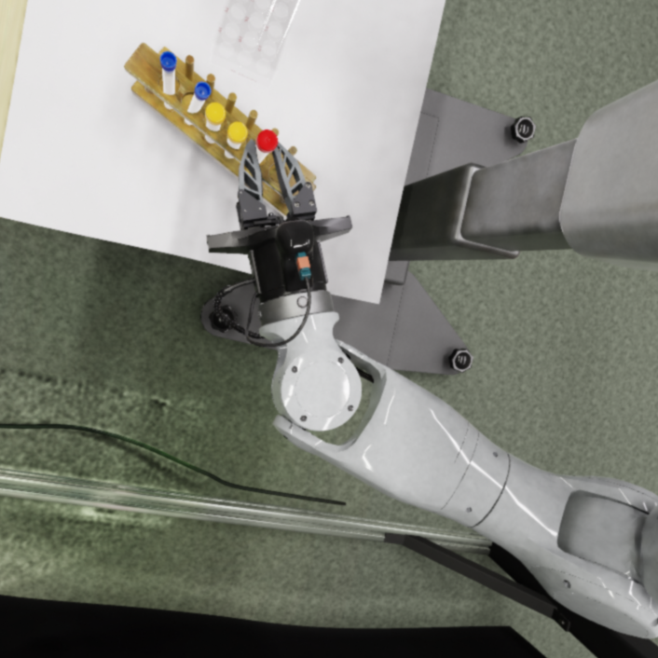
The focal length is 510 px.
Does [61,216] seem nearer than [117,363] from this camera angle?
Yes

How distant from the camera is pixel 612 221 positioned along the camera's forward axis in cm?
43.9

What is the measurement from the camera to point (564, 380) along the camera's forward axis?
5.160ft

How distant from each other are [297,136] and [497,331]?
3.292ft

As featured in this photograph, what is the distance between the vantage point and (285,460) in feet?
4.457

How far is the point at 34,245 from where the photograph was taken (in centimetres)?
113.6

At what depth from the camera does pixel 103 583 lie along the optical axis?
126.6 centimetres

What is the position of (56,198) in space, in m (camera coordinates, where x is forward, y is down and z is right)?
(0.606, -0.158, -0.329)

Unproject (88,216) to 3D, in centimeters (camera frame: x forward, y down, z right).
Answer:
(61.7, -13.8, -29.6)

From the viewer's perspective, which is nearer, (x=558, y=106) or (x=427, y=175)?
(x=427, y=175)

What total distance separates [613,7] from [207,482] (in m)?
1.741

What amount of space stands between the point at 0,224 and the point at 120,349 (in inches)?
14.83

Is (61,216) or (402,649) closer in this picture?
(61,216)

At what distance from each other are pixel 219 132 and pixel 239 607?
1.265 meters

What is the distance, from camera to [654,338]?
164.9 cm

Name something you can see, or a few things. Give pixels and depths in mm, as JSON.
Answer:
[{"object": "clear plastic rack", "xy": [252, 44], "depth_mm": 643}]

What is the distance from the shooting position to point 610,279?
5.168 feet

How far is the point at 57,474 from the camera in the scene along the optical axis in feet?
3.957
